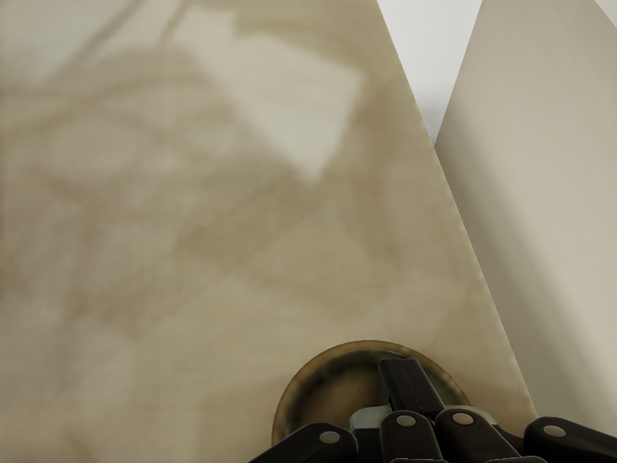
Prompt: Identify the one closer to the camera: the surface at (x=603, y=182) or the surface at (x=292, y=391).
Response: the surface at (x=292, y=391)

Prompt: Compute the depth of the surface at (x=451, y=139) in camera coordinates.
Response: 73.2 cm

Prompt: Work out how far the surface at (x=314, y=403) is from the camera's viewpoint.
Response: 16.6 cm

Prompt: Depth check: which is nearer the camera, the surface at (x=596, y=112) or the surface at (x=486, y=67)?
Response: the surface at (x=596, y=112)

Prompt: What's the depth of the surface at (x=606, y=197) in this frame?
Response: 43.4 cm

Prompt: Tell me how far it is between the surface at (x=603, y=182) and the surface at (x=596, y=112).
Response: 5.7 cm

